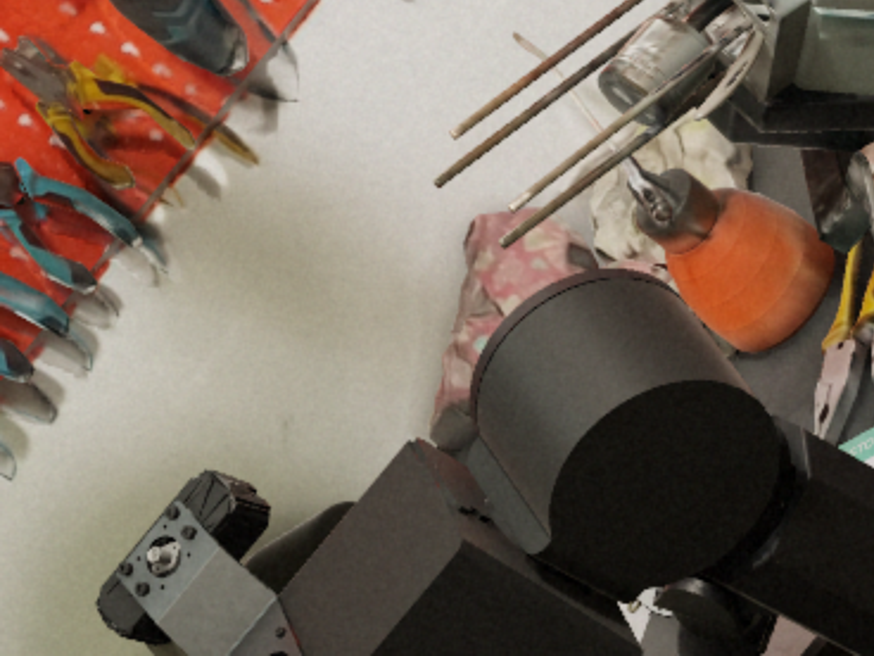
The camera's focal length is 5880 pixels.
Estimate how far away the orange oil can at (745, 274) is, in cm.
366.0
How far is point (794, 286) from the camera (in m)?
3.64
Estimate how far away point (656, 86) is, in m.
3.24
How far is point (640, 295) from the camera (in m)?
2.82
